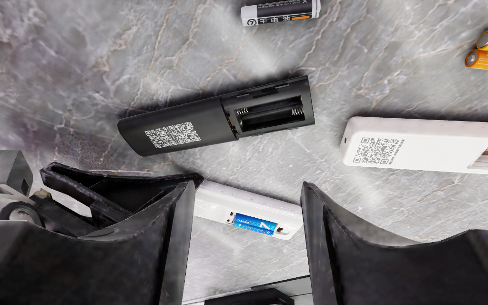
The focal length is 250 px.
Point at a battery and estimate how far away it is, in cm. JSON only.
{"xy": [257, 15], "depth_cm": 13.8}
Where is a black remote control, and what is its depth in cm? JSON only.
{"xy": [175, 135], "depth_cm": 19.7}
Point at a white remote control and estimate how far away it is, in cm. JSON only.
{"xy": [418, 144], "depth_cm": 17.5}
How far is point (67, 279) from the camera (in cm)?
4.1
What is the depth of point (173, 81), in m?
0.183
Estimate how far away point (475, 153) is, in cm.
17.6
